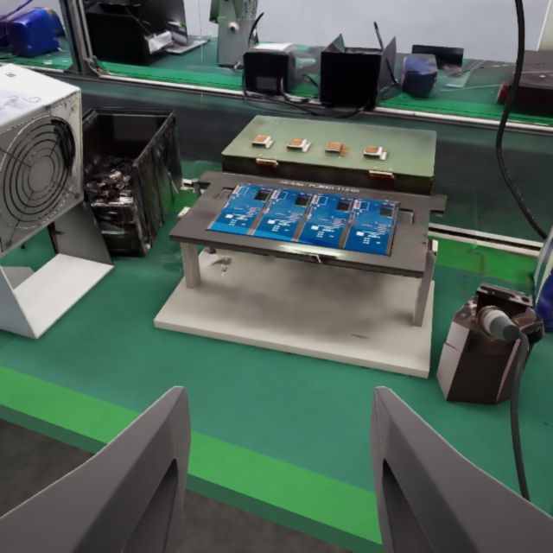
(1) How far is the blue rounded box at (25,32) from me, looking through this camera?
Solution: 149.4 centimetres
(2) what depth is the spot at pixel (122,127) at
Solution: 80.9 centimetres
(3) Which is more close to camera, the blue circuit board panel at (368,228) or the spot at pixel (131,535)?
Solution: The spot at pixel (131,535)
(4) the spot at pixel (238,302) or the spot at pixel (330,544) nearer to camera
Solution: The spot at pixel (238,302)
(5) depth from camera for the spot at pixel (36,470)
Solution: 129.0 centimetres
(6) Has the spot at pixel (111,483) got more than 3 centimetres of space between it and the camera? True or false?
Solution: True
